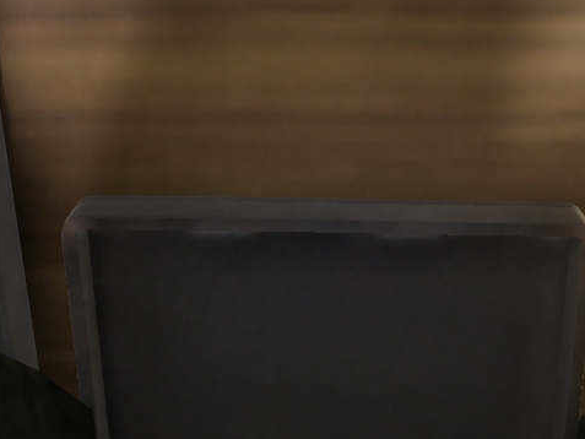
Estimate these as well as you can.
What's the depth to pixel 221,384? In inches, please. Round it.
4 inches
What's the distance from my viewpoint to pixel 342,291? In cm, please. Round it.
9 centimeters
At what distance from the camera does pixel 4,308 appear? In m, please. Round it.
0.13 meters
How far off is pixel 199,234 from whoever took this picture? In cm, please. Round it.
9 centimeters
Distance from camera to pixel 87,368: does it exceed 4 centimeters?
yes
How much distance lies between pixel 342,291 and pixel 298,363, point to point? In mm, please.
10 millimeters
